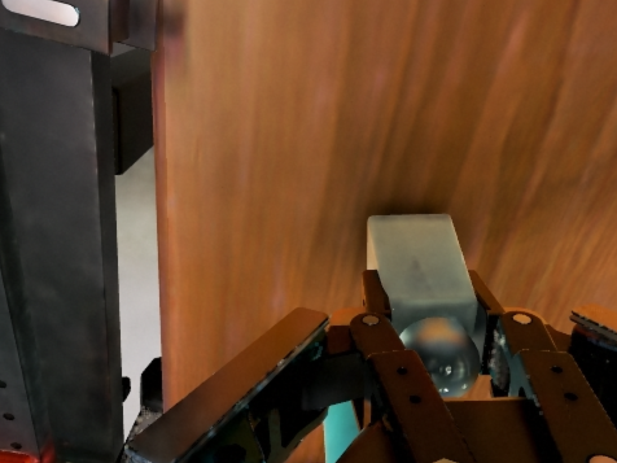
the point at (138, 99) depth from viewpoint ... 442 millimetres
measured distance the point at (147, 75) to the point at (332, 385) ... 419 millimetres
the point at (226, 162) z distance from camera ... 187 millimetres
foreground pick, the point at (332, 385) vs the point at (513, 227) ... The point at (332, 385)
